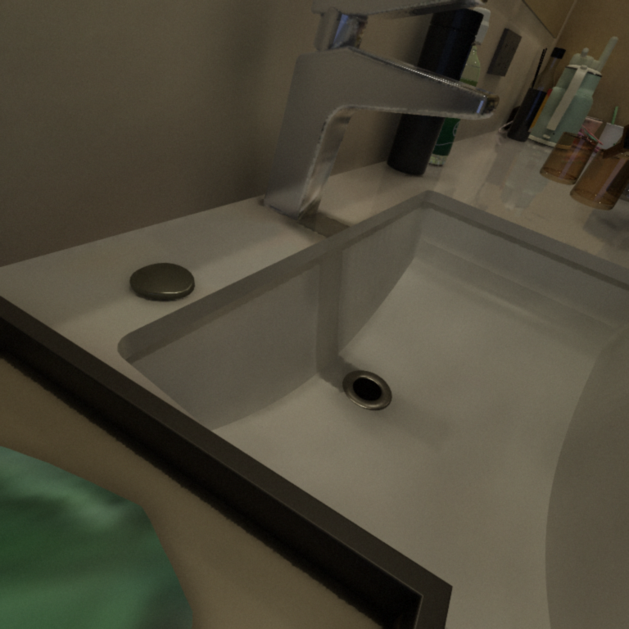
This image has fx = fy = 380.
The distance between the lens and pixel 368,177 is 22.5 inches.
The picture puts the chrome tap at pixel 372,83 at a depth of 11.7 inches.
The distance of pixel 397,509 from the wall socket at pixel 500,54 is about 40.5 inches.
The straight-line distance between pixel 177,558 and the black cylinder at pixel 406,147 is 24.2 inches.
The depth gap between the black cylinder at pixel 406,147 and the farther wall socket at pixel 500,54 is 11.6 inches.
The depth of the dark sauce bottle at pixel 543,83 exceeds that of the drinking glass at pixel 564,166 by 12.8 inches.
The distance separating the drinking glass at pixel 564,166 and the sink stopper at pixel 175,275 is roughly 34.4 inches.
